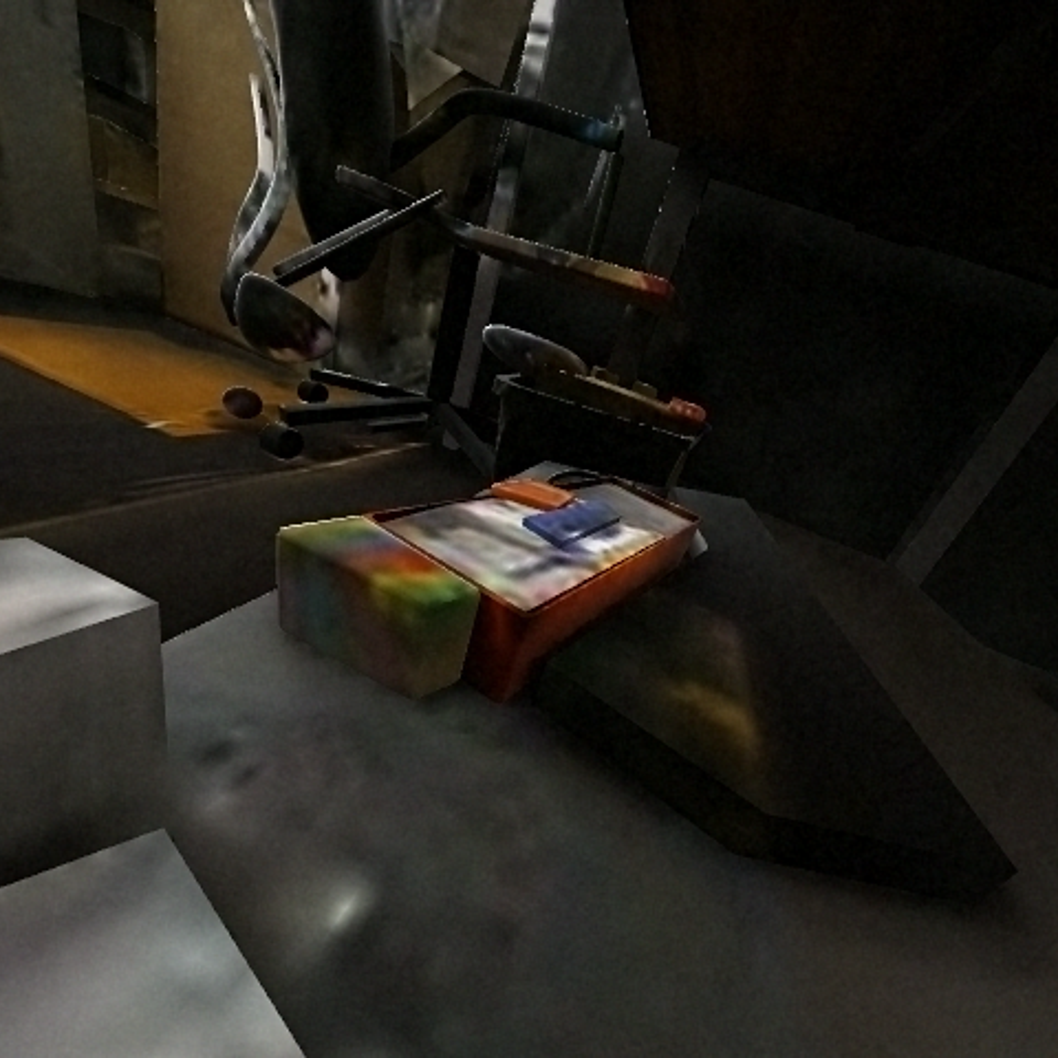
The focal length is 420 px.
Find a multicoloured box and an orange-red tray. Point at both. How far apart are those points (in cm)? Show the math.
Multicoloured box: at (373, 622), depth ≈ 19.3 cm
Orange-red tray: at (505, 627), depth ≈ 20.3 cm
Gap across the image ≈ 5.8 cm
Depth gap = 20.3 - 19.3 = 1.0 cm
Straight-line distance = √(gap across the image² + depth gap²) = √(5.8² + 1.0²) = 5.9 cm
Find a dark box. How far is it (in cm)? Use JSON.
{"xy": [728, 657], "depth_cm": 28.2}
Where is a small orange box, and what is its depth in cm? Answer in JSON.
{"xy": [536, 494], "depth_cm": 32.5}
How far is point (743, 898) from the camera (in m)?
0.18
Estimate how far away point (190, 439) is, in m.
0.68
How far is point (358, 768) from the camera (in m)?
0.17
